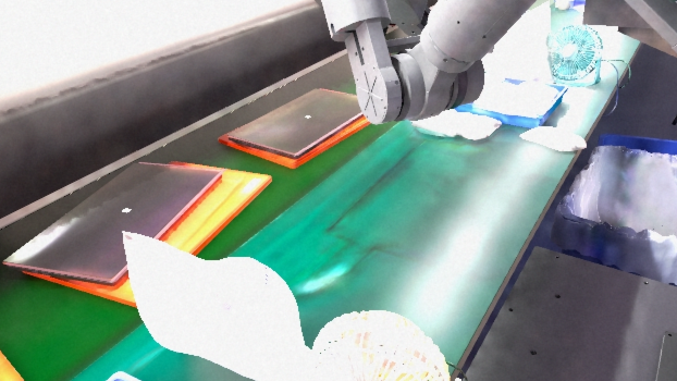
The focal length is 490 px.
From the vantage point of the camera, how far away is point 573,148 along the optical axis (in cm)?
100.4

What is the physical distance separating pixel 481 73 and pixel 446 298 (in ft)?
1.015

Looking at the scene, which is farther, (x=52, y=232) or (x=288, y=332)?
(x=52, y=232)

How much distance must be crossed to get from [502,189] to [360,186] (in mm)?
268

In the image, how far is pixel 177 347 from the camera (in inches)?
19.08

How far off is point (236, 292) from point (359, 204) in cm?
47.3

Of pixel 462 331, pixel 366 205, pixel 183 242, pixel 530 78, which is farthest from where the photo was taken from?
pixel 530 78

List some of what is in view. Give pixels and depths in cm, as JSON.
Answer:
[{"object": "orange board", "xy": [207, 210], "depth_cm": 92.2}, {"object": "closed grey laptop", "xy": [322, 109], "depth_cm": 125.0}, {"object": "white bag", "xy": [259, 326], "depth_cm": 46.4}]

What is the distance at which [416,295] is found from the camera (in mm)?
693

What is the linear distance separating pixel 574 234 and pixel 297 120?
2.786ft

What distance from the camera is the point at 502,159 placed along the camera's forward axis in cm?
100.7

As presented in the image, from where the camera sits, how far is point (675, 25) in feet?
1.165

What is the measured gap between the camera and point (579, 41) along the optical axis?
4.168 ft

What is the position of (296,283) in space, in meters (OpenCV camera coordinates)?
(-0.064, 0.141, 0.737)

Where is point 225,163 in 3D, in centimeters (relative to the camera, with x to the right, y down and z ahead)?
(-25.7, -6.1, 110.7)

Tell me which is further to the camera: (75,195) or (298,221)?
(75,195)

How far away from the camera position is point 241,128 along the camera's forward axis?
1.187 m

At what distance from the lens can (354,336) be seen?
43.3 centimetres
